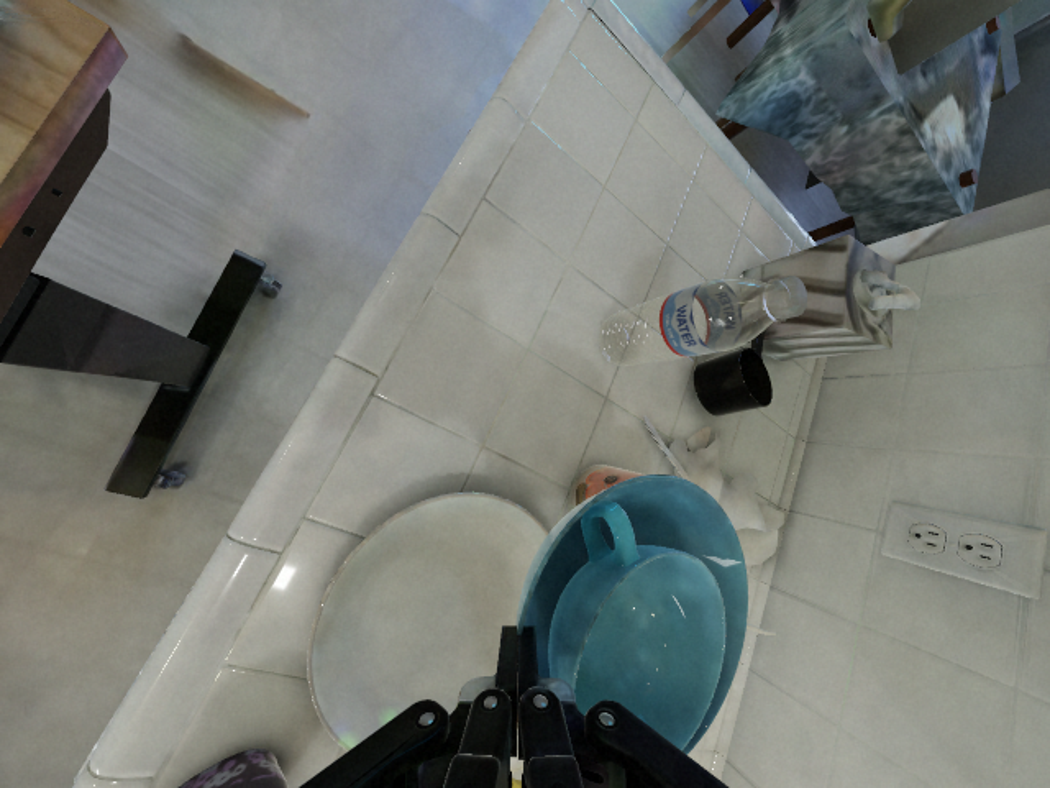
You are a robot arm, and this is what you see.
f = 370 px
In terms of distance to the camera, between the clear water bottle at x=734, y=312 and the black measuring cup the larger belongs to the black measuring cup.
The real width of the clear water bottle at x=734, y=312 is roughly 59 mm.
